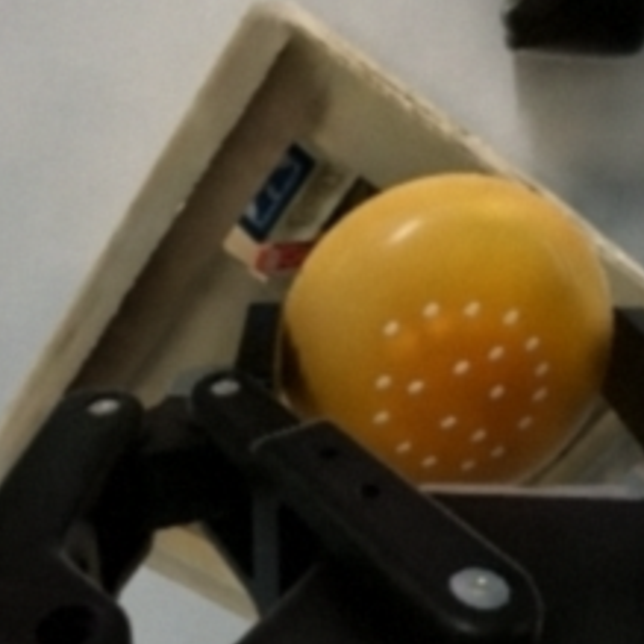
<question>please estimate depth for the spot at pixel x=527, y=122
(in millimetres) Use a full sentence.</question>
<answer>Measured from the camera, the spot at pixel x=527, y=122 is 291 millimetres away.</answer>
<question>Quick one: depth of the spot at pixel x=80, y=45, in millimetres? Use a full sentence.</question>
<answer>In camera coordinates, the spot at pixel x=80, y=45 has a depth of 279 millimetres.</answer>
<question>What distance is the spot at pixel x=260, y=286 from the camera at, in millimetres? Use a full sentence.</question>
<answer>In this image, the depth of the spot at pixel x=260, y=286 is roughly 181 millimetres.</answer>
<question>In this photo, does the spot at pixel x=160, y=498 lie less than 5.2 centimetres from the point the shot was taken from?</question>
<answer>No</answer>
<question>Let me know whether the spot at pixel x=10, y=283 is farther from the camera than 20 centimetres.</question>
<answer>Yes</answer>
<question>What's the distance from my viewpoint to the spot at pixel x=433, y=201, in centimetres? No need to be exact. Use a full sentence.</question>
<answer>The depth of the spot at pixel x=433, y=201 is 14 centimetres.</answer>
